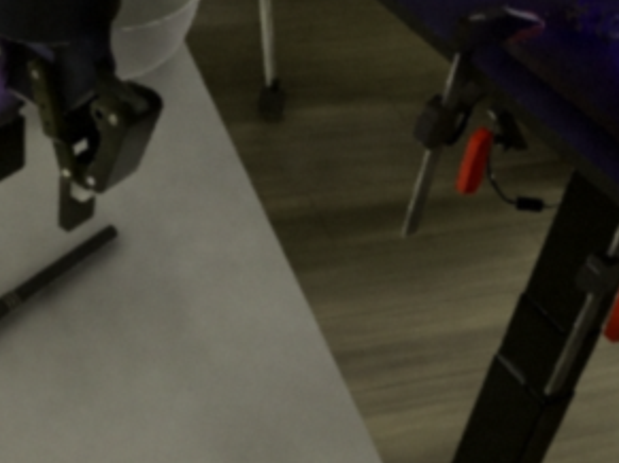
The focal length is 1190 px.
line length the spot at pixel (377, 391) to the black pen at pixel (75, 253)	1.16 m
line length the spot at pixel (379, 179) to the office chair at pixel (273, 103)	0.25 m
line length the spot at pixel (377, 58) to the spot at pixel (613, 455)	1.03 m
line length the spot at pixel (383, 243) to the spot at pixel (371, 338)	0.23 m
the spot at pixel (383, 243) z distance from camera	2.07 m
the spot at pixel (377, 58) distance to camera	2.49 m
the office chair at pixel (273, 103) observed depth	2.24 m
